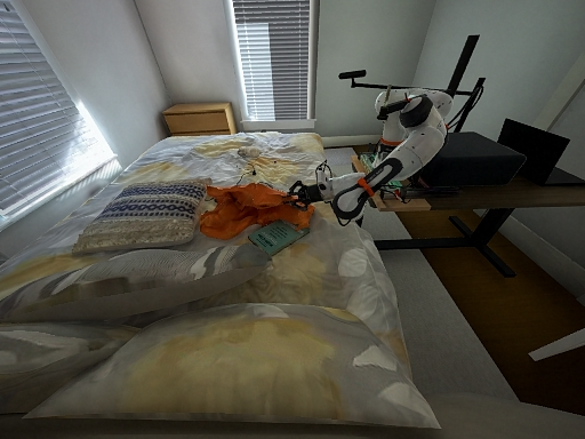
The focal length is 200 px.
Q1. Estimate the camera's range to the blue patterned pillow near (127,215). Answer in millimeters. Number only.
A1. 897

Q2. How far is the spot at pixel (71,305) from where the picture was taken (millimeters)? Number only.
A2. 451

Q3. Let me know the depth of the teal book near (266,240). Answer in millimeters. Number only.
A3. 871

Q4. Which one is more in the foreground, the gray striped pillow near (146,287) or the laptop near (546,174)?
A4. gray striped pillow

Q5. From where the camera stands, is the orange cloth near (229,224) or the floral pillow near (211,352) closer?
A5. floral pillow

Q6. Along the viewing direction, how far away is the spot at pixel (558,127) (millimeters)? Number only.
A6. 1357

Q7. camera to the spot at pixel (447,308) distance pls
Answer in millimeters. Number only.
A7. 1297

